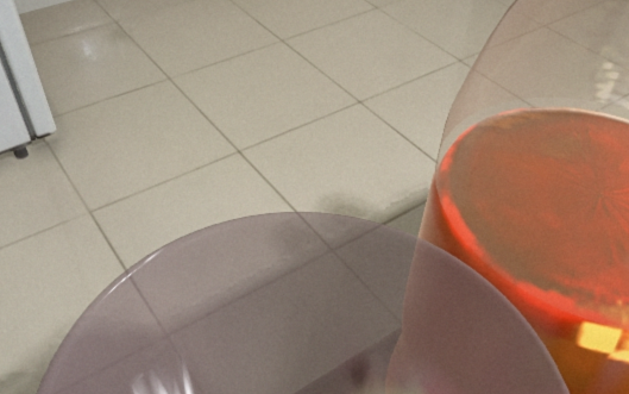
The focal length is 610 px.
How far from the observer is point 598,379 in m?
0.14

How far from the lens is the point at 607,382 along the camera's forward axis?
14.1 centimetres

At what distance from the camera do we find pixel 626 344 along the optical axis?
13.2 cm

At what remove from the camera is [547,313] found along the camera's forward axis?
134mm
